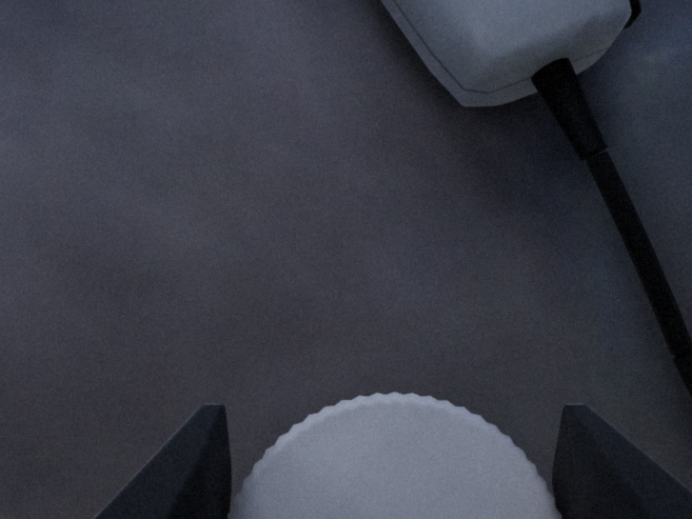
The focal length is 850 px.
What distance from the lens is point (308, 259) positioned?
0.682ft

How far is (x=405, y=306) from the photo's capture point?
20.6cm

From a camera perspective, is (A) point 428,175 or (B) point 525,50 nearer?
(B) point 525,50

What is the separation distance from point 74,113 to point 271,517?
140mm

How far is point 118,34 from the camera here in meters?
0.221

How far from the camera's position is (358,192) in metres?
0.212

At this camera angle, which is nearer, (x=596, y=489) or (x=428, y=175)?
(x=596, y=489)

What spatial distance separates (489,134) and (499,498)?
0.405 feet

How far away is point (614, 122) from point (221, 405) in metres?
0.146

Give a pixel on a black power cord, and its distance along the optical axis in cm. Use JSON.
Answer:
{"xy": [647, 256], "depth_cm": 18.7}

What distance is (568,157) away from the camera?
21.5 centimetres

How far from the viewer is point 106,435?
19.8 centimetres

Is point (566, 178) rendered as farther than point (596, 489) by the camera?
Yes

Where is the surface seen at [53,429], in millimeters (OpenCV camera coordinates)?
(-67, 39, 198)

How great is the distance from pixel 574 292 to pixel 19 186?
0.138 meters

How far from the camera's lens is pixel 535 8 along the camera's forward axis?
0.181 m

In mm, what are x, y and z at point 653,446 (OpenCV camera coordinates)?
(72, 43, 199)

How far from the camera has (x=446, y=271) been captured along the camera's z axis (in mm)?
208
